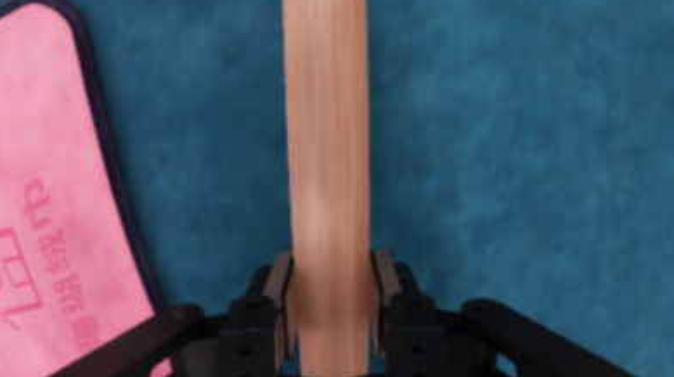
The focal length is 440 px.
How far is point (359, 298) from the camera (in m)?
0.139
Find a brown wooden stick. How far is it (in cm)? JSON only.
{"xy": [314, 38], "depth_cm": 11.6}
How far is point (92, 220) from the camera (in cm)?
20.6
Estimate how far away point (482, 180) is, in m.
0.206
